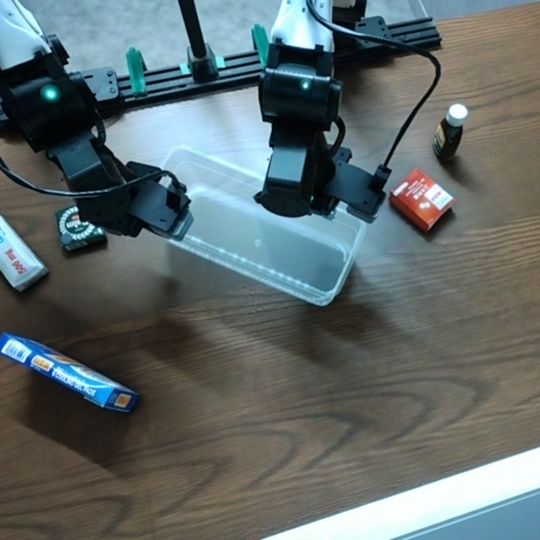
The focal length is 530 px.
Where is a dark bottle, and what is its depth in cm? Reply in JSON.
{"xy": [449, 134], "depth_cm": 87.2}
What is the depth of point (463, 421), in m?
0.782
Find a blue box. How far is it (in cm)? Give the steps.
Pixel: (70, 370)
Edges: (0, 337), (132, 406)
Size in the image = √((132 − 0)² + (406 − 337)²) = 149 px
Actual size ≈ 19.2 cm
Distance = focal length × actual size ÷ size in the image = 530 × 19.2 ÷ 149 = 68.3 cm
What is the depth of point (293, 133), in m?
0.578
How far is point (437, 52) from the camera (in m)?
1.029
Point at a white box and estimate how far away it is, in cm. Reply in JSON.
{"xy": [24, 269], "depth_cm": 80.0}
